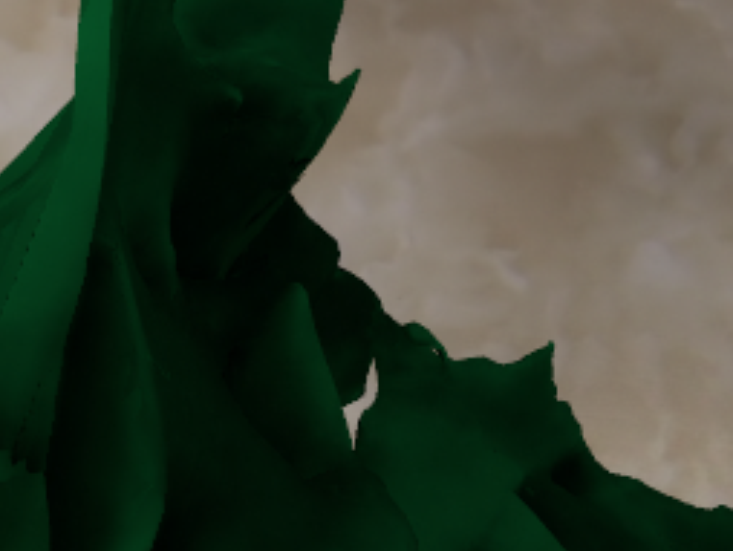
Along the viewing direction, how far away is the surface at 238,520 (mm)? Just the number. 108
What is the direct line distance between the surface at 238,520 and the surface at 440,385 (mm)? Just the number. 108
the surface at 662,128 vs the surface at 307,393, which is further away surface at 662,128
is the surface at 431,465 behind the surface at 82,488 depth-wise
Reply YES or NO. YES
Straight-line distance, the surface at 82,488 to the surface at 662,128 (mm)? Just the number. 349
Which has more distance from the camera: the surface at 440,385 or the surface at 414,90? surface at 414,90
